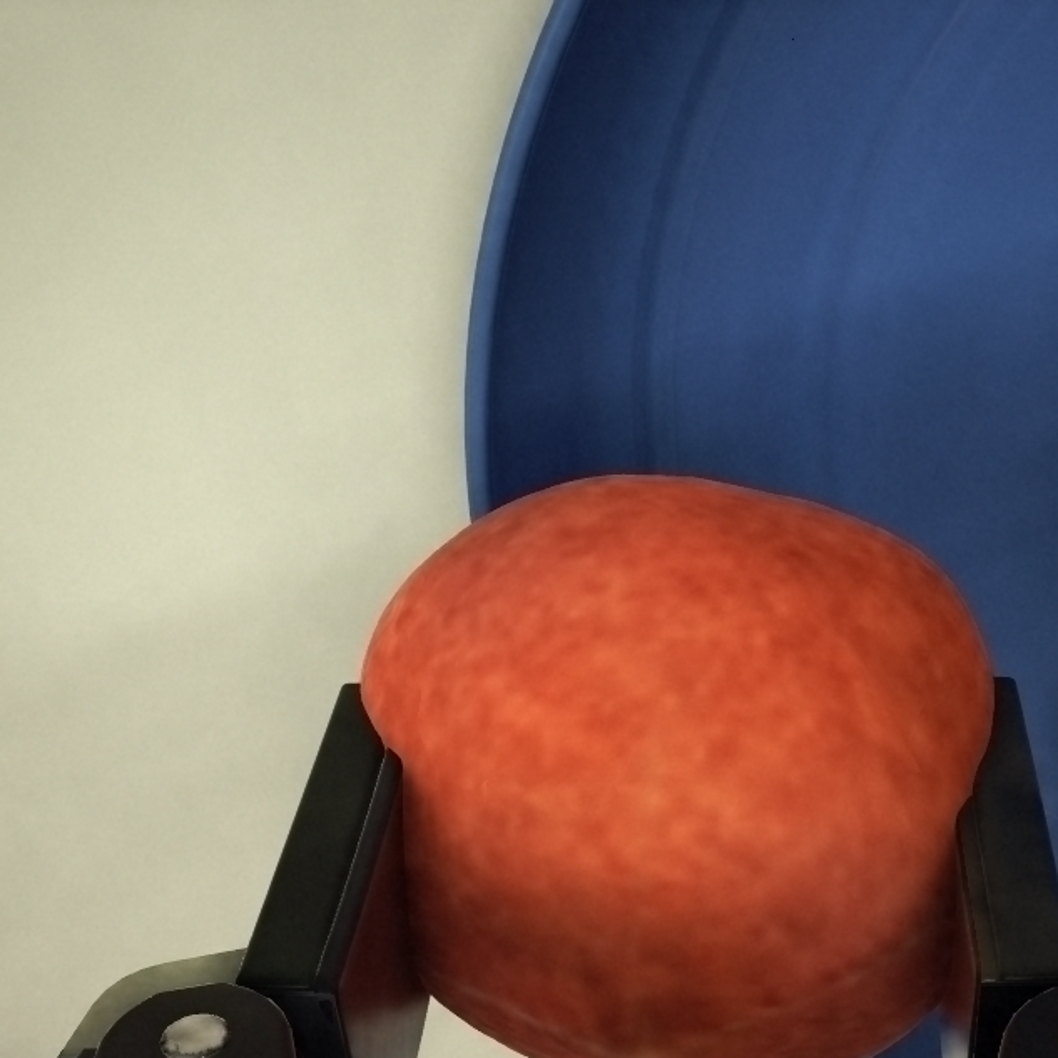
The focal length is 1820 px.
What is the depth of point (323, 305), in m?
0.230
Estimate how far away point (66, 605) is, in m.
0.257
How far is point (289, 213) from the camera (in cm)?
22.4
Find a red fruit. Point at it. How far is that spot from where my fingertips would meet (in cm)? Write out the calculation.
Where the fingertips would meet: pixel (680, 785), depth ≈ 15.9 cm
Red fruit: pixel (567, 682), depth ≈ 13.5 cm
Ahead = object depth - fingertip depth = 13.5 - 15.9 = -2.4 cm
Right of the fingertips ≈ -0.7 cm
Down from the fingertips ≈ -1.0 cm
Distance = √(ahead² + right² + down²) = √((-2.4)² + (-0.7)² + (-1.0)²) = 2.7 cm
